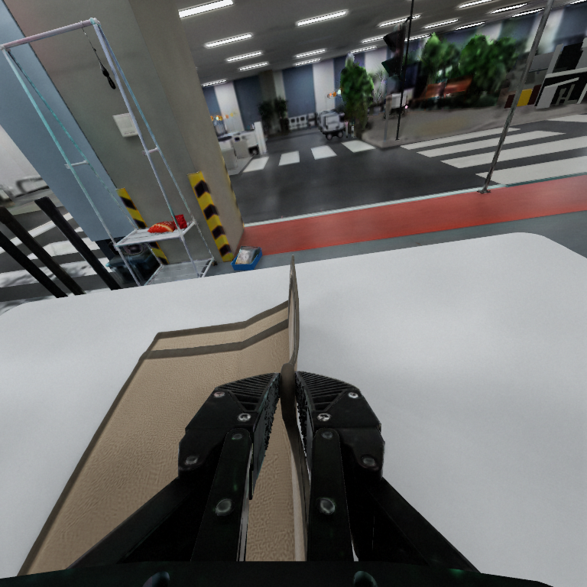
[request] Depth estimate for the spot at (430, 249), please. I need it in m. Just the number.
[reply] 0.469
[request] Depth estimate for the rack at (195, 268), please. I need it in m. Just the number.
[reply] 1.828
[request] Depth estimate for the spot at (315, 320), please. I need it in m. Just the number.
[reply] 0.369
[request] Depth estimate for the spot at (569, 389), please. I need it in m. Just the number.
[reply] 0.239
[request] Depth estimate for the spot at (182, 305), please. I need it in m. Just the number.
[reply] 0.457
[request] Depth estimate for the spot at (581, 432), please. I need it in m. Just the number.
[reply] 0.211
